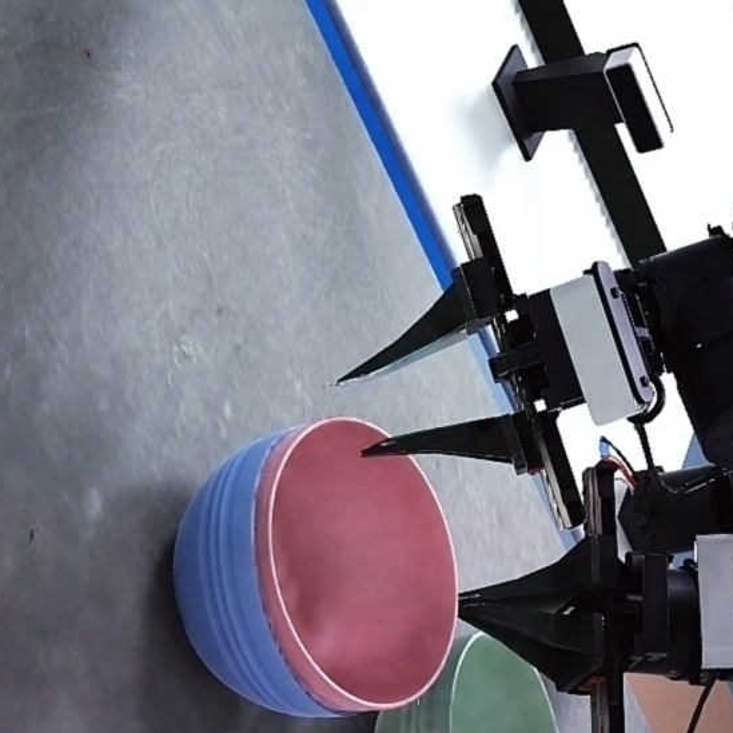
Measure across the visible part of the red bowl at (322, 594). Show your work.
Physical size ≈ 14.8 cm
Edges: (331, 416), (380, 710)
Apparent size = √((380 - 331)² + (710 - 416)²) = 298 px
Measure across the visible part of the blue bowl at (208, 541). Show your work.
Physical size ≈ 12.6 cm
Edges: (229, 458), (278, 711)
Apparent size = √((278 - 229)² + (711 - 458)²) = 258 px
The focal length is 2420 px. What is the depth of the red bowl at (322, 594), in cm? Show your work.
Distance from the camera = focal length × physical size / apparent size = 2420 × 14.8 / 298 = 120.2 cm
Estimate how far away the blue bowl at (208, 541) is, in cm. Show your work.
Distance from the camera = focal length × physical size / apparent size = 2420 × 12.6 / 258 = 118.2 cm
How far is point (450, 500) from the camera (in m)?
1.519
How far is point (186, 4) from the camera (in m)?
1.339
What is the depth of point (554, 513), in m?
1.176
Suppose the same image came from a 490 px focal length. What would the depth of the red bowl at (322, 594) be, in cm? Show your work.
Distance from the camera = focal length × physical size / apparent size = 490 × 14.8 / 298 = 24.3 cm
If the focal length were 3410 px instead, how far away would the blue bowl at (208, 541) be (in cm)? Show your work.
Distance from the camera = focal length × physical size / apparent size = 3410 × 12.6 / 258 = 166.5 cm
